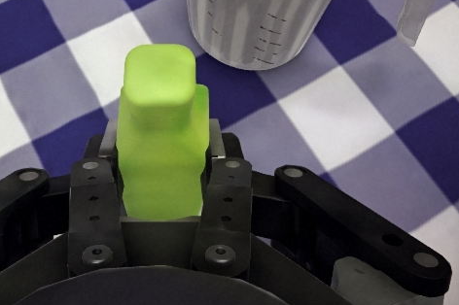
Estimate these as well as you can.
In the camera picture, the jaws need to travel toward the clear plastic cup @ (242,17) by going up.
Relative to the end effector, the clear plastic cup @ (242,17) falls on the right.
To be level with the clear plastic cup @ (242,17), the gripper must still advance 3.9 centimetres.
